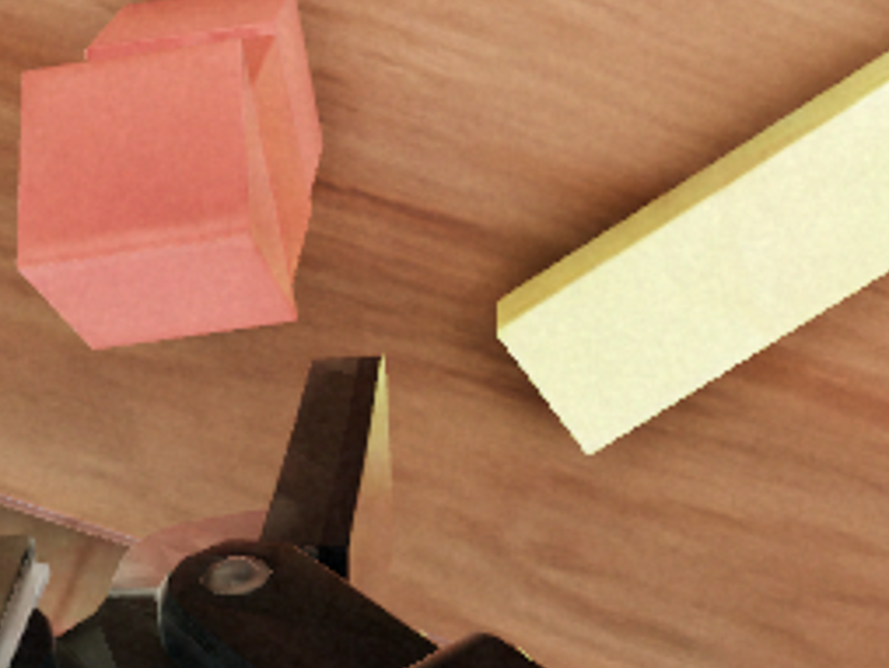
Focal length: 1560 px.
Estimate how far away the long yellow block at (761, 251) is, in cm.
26.9
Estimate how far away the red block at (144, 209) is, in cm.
21.3
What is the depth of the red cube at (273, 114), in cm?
23.2
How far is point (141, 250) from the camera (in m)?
0.190
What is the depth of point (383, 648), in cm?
10.3
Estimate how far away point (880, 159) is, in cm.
26.0
